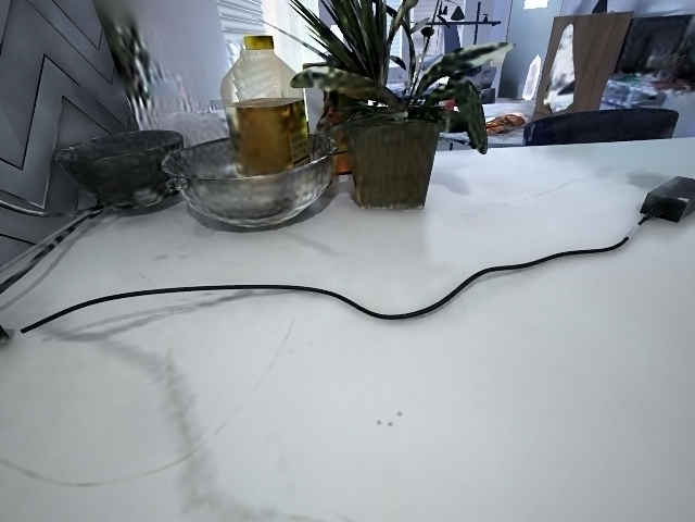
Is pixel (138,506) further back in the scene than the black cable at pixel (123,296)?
no

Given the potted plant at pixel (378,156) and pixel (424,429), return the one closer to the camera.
pixel (424,429)

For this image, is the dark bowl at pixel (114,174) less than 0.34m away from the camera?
no

